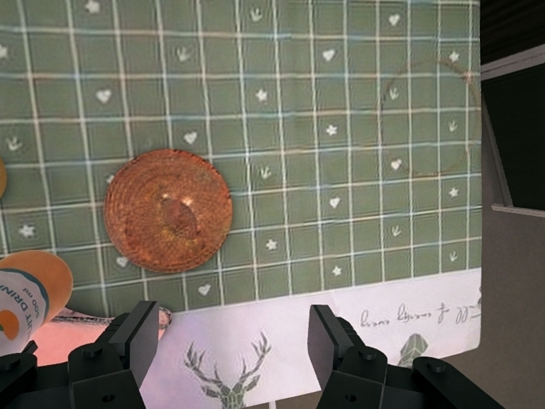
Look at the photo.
1. how much deeper in the frame is the point at (427, 245) than the brown round coaster at (160, 218)
Measure in millimeters. Leave out the unit.
104
2. how much deeper in the frame is the point at (336, 218) than the point at (21, 397)
Measure in millimeters. Leave out the unit.
415
3. how much deeper in the frame is the point at (465, 237) than the point at (236, 148)
Measure in millimeters. Leave out the unit.
100
4. how much deeper in the frame is the point at (309, 107) than the point at (5, 287)
Measure in millimeters. Leave out the unit.
240
